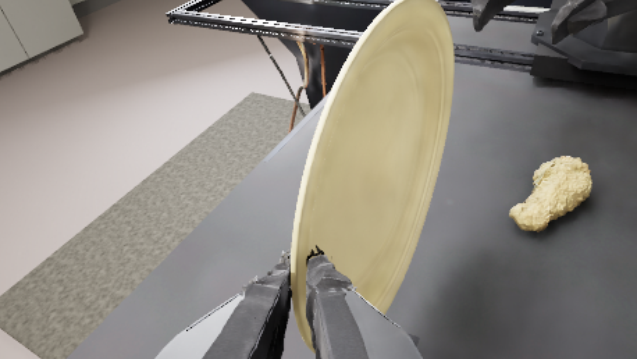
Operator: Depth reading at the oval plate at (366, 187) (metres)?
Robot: 0.218m
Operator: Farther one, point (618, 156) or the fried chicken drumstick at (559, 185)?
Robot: point (618, 156)
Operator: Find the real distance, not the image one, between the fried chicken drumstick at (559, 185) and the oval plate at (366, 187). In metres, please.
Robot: 0.221m
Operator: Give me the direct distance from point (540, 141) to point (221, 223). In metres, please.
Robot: 0.334m
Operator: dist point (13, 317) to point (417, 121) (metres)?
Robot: 1.409m
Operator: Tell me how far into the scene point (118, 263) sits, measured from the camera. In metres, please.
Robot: 1.342m
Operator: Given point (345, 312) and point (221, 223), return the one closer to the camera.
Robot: point (345, 312)
